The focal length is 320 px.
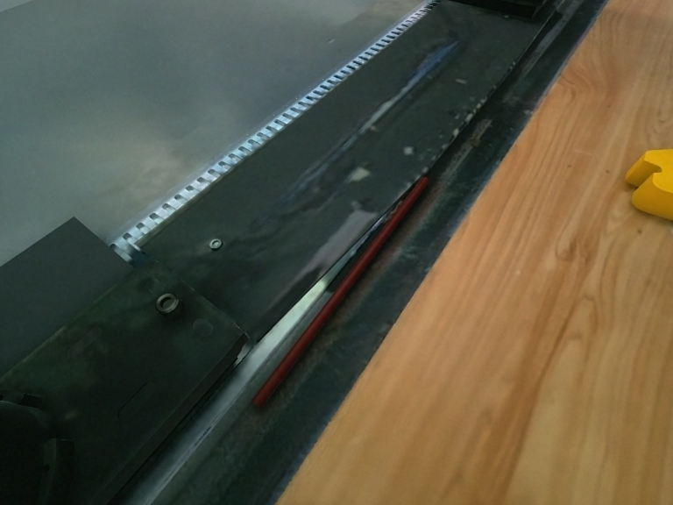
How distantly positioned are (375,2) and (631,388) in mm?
440

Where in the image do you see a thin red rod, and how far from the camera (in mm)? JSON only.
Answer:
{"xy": [274, 376], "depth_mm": 150}

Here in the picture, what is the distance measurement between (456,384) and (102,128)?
0.322 meters

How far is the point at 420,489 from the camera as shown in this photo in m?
0.125

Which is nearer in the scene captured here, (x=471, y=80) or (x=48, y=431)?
(x=48, y=431)

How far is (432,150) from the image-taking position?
0.233 m

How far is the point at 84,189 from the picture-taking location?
0.228 m

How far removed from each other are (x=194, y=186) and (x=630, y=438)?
26.8 cm

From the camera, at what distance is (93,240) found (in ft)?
0.591

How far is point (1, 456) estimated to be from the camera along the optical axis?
9.5 centimetres

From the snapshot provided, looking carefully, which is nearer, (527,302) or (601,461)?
(601,461)

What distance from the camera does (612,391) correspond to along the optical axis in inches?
5.57

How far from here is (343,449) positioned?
13.4 centimetres

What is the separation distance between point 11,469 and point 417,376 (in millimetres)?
145

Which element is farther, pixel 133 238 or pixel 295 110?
pixel 295 110

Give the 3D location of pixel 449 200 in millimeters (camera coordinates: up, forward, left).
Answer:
(35, 213, -75)

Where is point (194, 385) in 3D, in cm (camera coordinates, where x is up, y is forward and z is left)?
(-5.3, 12.8, 5.6)

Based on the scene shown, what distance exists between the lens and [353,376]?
155mm
